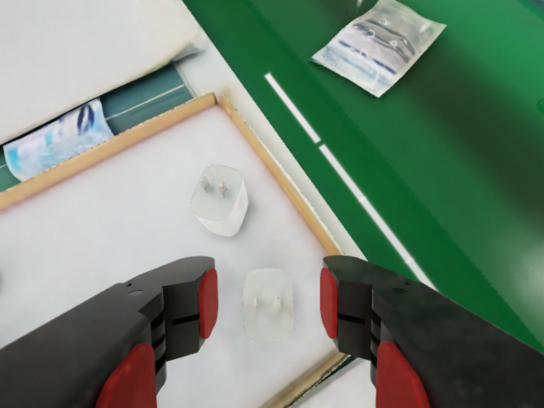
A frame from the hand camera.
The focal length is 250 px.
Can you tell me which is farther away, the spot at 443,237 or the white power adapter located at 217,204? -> spot at 443,237
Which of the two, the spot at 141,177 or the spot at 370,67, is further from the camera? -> spot at 370,67
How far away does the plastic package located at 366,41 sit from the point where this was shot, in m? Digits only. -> 0.305
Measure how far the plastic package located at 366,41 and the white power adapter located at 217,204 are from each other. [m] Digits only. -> 0.279
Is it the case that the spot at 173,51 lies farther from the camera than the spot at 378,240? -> Yes
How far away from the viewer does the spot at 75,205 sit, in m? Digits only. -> 0.218
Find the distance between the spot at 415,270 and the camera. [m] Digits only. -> 0.225
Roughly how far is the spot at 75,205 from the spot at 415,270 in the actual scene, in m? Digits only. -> 0.307
